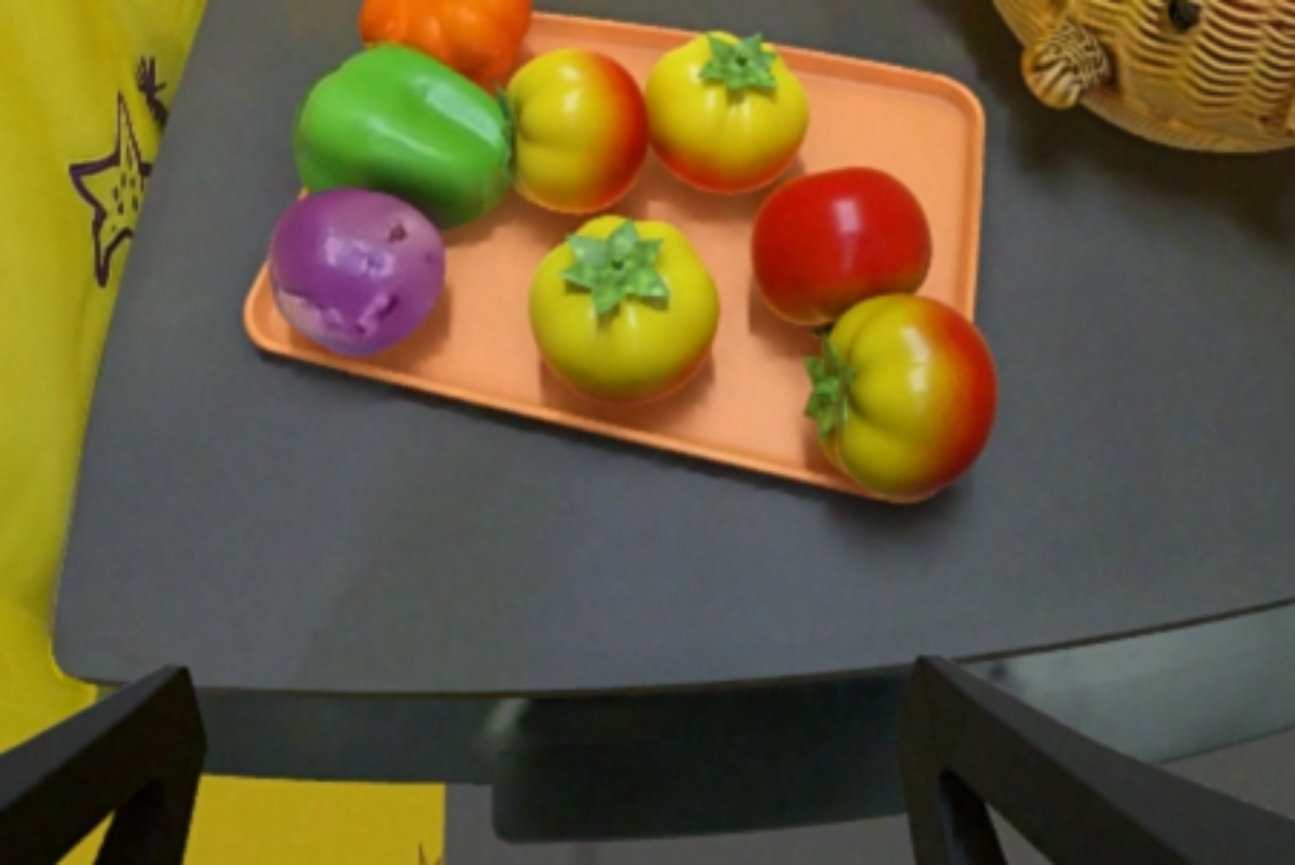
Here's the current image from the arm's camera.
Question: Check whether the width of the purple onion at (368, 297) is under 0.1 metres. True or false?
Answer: True.

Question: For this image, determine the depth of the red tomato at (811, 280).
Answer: 0.336 metres.

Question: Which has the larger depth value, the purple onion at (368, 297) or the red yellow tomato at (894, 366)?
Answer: The purple onion.

